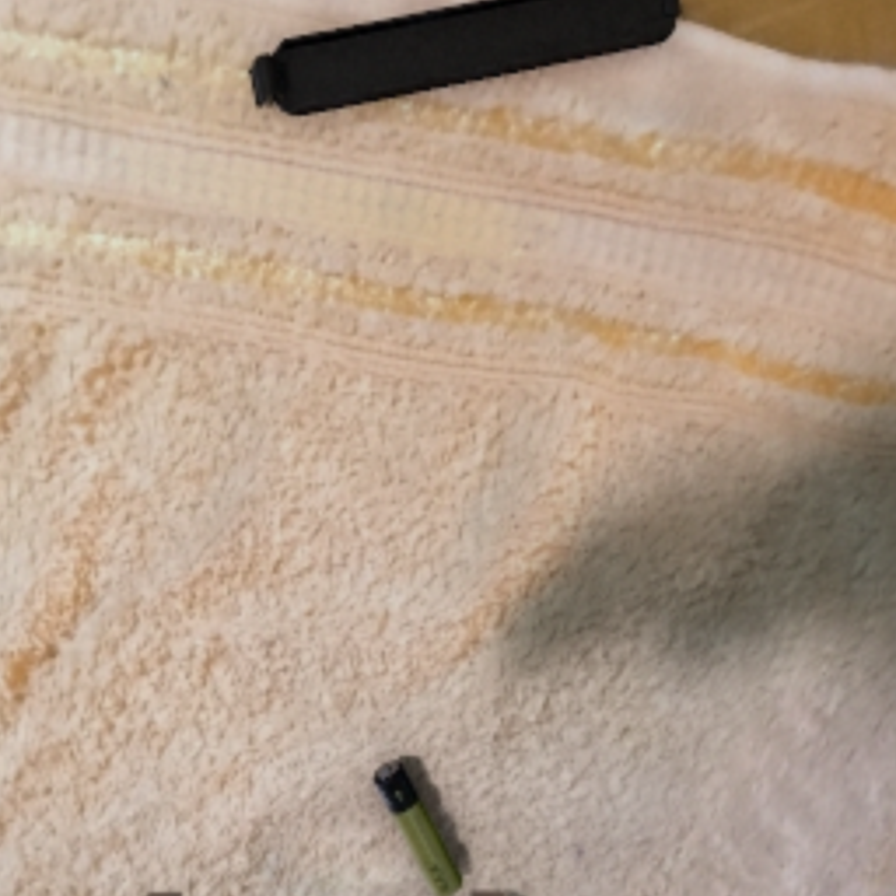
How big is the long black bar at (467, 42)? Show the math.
Real size ≈ 11.7 cm
Edge pixels: (252, 85), (678, 0)
Apparent size = √((678 - 252)² + (85 - 0)²) = 434 px
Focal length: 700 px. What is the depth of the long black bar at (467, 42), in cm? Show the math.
Depth = focal length · real size / apparent size = 700 · 11.7 / 434 = 18.9 cm
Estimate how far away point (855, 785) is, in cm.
22.6
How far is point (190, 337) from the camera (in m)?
0.195
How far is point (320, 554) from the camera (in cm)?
20.6
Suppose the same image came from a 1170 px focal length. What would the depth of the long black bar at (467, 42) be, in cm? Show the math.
Depth = focal length · real size / apparent size = 1170 · 11.7 / 434 = 31.5 cm
